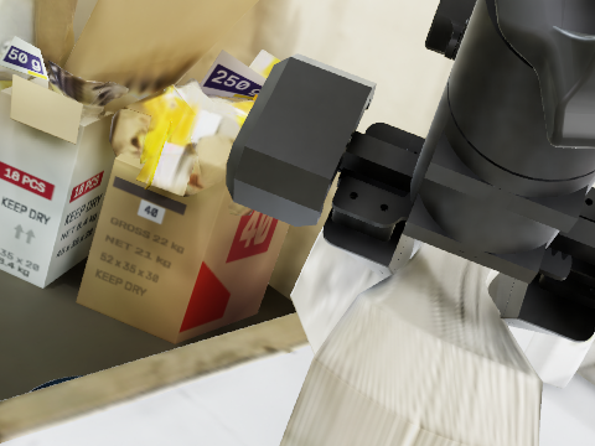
I want to know how far the spot at x=487, y=160 is from the camera. In feet, please. A rough figure will do.
Answer:
About 1 foot.
Checking: how far is the spot at x=487, y=160 from the spot at x=108, y=349? In feet, please. A rough figure will do.
Answer:
About 6 feet.
Along the viewing direction, how far away is the spot at x=436, y=55? In feet, please. A rough figure will do.
Answer:
About 7 feet.
What's the depth of the spot at x=160, y=338 in this frame? In feet, please. A rough figure will do.
Answer:
About 7 feet.
Relative to the camera, is the spot at x=176, y=273 farther off than the spot at x=575, y=182? (Y/N)
Answer:
Y.
